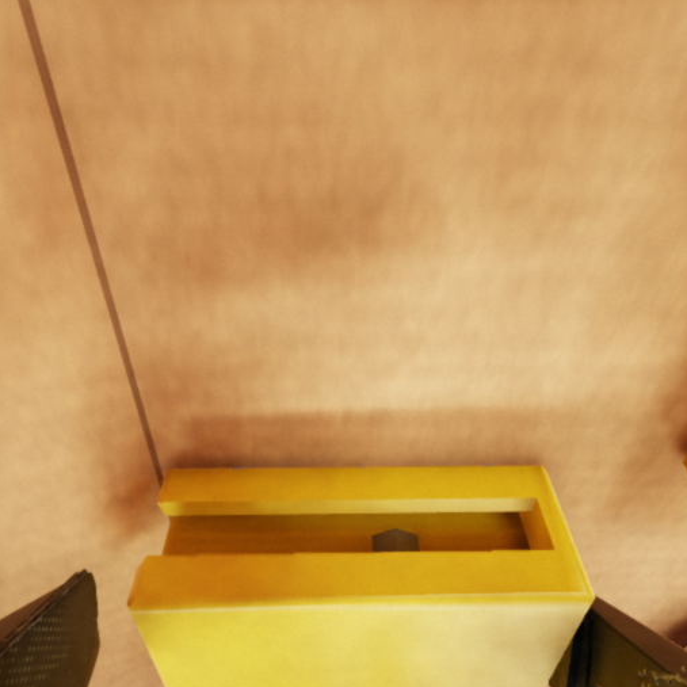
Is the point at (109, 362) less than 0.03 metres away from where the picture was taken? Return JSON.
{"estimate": false}
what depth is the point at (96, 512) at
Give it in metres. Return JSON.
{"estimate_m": 0.09}
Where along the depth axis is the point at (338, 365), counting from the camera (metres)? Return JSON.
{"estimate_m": 0.08}
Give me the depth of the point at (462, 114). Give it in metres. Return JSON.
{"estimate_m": 0.06}
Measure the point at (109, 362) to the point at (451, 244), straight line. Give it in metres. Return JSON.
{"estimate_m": 0.05}
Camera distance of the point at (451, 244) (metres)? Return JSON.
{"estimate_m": 0.07}
